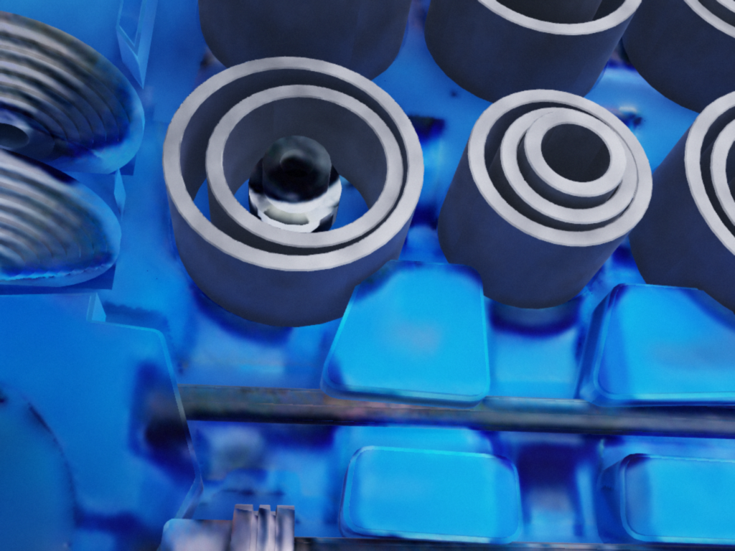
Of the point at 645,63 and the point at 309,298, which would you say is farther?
the point at 645,63

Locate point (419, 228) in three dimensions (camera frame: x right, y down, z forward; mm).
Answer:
(20, -18, 296)

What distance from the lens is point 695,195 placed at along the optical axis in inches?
10.34

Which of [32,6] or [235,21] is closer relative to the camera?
[235,21]

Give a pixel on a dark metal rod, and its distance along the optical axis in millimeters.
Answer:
[352, 415], 250 millimeters

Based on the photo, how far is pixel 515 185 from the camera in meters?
0.250

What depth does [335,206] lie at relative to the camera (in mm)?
284

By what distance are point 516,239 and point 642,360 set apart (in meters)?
0.058

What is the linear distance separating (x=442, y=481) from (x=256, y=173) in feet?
0.421

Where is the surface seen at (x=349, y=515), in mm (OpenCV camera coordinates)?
(-5, 69, 226)

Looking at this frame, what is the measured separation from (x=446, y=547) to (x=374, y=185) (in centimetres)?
12.9

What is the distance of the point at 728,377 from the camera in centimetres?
25.9

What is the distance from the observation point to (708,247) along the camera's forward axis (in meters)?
0.262

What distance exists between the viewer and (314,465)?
0.250 m

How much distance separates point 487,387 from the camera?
0.818ft

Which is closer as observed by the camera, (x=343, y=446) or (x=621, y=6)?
(x=343, y=446)

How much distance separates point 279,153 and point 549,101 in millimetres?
96

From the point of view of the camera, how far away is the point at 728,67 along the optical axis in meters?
0.317
